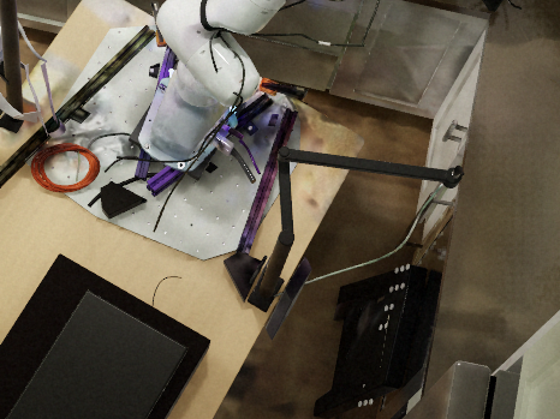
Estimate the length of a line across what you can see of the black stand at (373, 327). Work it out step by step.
True span ≈ 32.4 cm
Opposite edges: (356, 406), (385, 272)
Span in the image = sqrt((385 - 356)^2 + (406 - 272)^2) = 137 px
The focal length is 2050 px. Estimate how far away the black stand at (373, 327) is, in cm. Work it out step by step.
Distance = focal length * true span / span in the image = 2050 * 32.4 / 137 = 484.8 cm
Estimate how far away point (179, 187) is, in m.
4.326
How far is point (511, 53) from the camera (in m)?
4.488
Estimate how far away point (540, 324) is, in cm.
429.3
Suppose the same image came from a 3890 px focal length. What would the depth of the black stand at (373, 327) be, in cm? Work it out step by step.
Distance = focal length * true span / span in the image = 3890 * 32.4 / 137 = 920.0 cm
